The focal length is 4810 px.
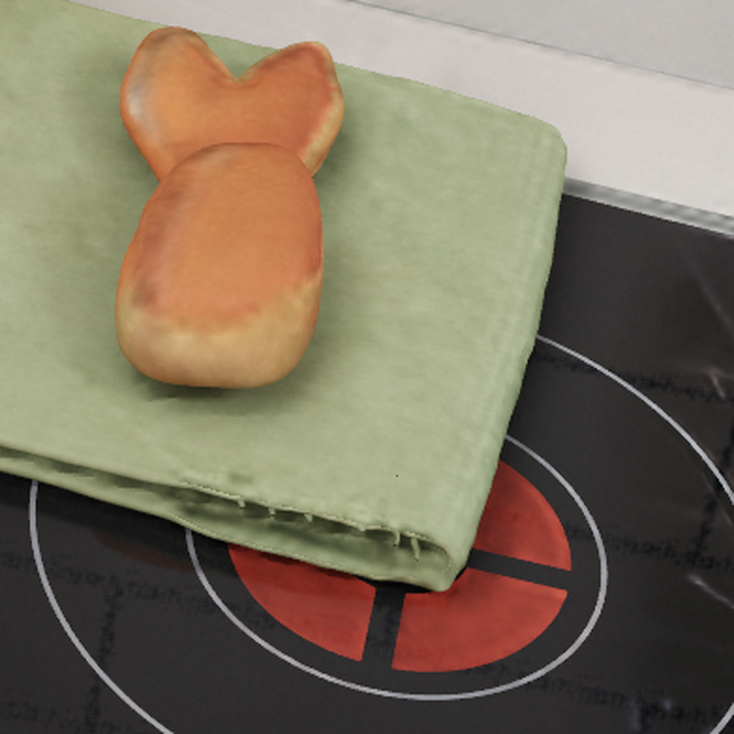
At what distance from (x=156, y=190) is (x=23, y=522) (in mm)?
55

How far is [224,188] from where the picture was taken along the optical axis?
688 millimetres

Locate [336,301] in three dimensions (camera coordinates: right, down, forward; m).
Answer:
(-0.004, -0.010, 0.708)

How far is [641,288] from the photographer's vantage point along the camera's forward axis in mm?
734

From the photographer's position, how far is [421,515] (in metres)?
0.675

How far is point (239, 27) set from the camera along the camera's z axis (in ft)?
2.529

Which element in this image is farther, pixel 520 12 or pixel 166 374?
pixel 520 12

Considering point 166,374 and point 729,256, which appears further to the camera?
point 729,256

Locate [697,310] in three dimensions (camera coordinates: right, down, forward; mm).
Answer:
(50, -9, 732)

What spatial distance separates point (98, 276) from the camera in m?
0.703

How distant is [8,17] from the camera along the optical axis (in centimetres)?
74.0

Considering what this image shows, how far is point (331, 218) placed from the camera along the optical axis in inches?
28.44

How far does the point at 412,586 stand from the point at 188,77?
0.301 feet

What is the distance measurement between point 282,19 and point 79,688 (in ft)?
0.531

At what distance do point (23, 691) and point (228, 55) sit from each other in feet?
0.455

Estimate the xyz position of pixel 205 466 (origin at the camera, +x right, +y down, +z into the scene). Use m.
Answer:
(-0.023, 0.014, 0.675)

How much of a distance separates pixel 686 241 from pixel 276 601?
0.111m

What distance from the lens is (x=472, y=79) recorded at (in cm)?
77.2

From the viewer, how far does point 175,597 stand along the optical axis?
0.665 m

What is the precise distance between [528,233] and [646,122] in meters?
0.052

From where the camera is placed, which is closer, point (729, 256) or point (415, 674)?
point (415, 674)
